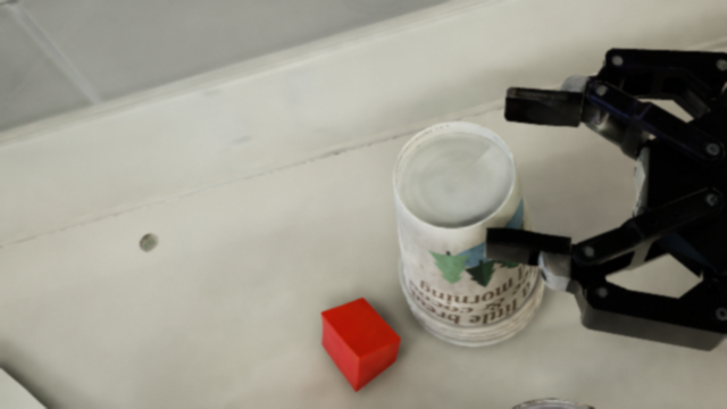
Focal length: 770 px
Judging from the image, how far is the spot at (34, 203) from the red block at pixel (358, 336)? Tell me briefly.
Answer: Around 27.0 centimetres.
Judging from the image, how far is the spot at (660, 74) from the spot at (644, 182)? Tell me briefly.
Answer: Around 6.2 centimetres.
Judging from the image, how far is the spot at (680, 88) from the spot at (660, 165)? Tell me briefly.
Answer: Around 5.7 centimetres.
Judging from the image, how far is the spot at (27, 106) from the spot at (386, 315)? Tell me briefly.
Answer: Around 26.4 centimetres.
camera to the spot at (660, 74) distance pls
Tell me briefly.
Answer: It's roughly 37.1 centimetres from the lens.
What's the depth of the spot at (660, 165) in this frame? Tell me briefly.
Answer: Roughly 34.7 centimetres.
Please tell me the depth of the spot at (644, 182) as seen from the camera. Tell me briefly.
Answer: Close to 34.4 centimetres.
